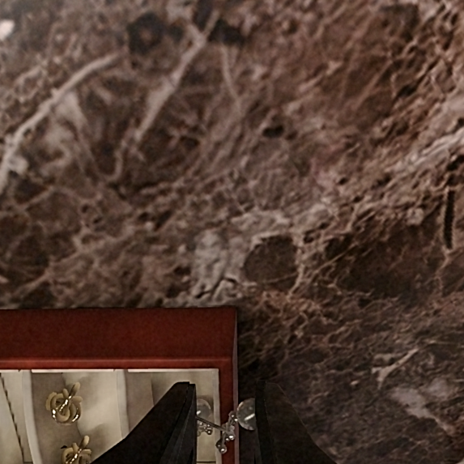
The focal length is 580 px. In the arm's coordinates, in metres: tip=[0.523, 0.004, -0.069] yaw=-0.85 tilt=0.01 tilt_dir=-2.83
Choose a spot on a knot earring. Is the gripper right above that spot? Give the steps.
Knot earring: at (68, 400)
Spot straight below the gripper: (229, 381)
Gap right in the image ≈ -0.045 m
Gap up in the image ≈ -0.011 m
Image right, in the arm's axes = (cos(yaw), sin(yaw)) = (cos(-0.85), sin(-0.85)) = (0.660, -0.751)
Image up, in the arm's axes = (-sin(yaw), cos(yaw)) = (0.751, 0.660)
Move = gap right × image right + gap up × image up = -0.045 × (0.660, -0.751) + (-0.011) × (0.751, 0.660) = (-0.038, 0.027) m
Target = tip + move = (0.523, 0.004) + (-0.038, 0.027) = (0.485, 0.031) m
Distance to move = √((-0.038)² + 0.027²) = 0.047 m
Lined up (within 0.02 m)? 0.047 ≥ 0.02, so no
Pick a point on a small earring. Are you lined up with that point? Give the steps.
Small earring: at (78, 451)
Spot straight below the gripper: (229, 381)
Gap right in the image ≈ -0.045 m
Gap up in the image ≈ -0.031 m
Image right, in the arm's axes = (cos(yaw), sin(yaw)) = (cos(-0.85), sin(-0.85)) = (0.660, -0.751)
Image up, in the arm's axes = (-sin(yaw), cos(yaw)) = (0.751, 0.660)
Move = gap right × image right + gap up × image up = -0.045 × (0.660, -0.751) + (-0.031) × (0.751, 0.660) = (-0.053, 0.013) m
Target = tip + move = (0.523, 0.004) + (-0.053, 0.013) = (0.470, 0.017) m
Distance to move = √((-0.053)² + 0.013²) = 0.055 m
Lined up (within 0.02 m)? 0.055 ≥ 0.02, so no
